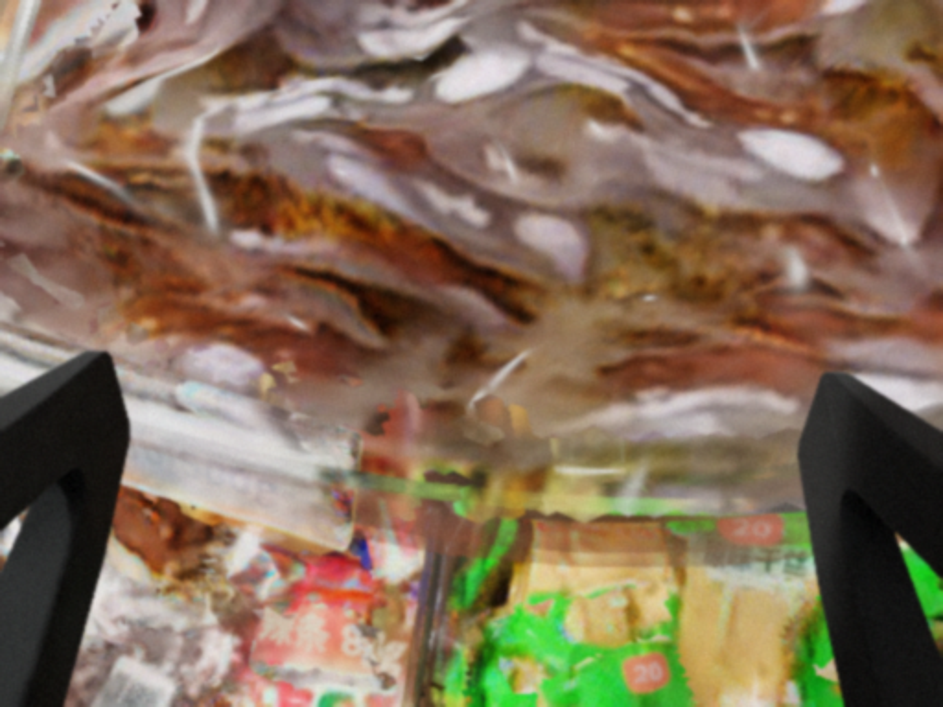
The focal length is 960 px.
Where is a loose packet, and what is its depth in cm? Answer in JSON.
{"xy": [315, 634], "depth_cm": 34.0}
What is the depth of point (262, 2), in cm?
16.8
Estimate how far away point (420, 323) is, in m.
0.17
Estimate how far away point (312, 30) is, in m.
0.17
